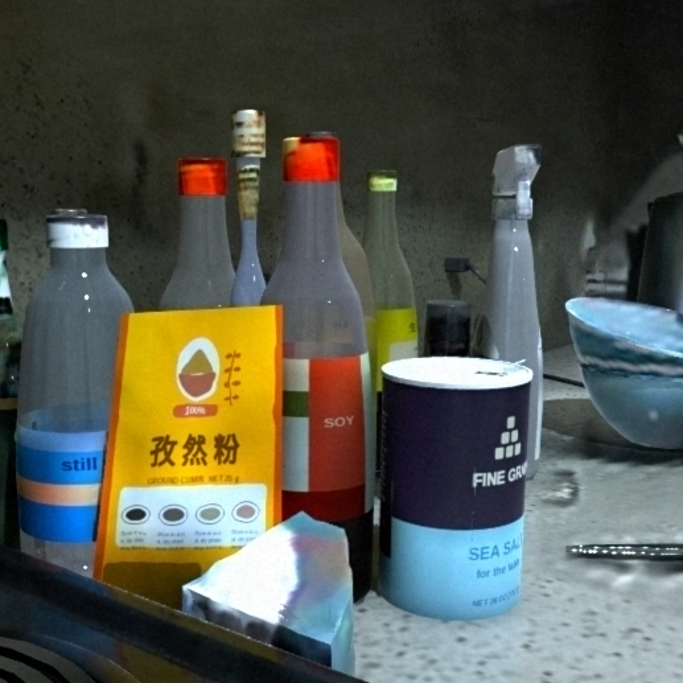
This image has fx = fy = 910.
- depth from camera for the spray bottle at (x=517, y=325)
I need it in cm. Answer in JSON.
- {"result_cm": 76}
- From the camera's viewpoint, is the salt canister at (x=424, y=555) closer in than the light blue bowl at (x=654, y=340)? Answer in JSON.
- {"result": true}
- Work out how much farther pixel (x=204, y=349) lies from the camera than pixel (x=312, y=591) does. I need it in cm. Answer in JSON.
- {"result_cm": 10}
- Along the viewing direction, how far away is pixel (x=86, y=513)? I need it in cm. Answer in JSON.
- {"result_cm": 49}
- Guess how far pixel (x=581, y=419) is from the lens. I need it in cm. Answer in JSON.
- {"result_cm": 101}
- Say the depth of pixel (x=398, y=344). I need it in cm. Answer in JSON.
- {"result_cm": 79}
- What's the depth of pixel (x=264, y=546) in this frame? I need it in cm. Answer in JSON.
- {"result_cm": 43}
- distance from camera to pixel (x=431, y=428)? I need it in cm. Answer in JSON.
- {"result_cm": 50}
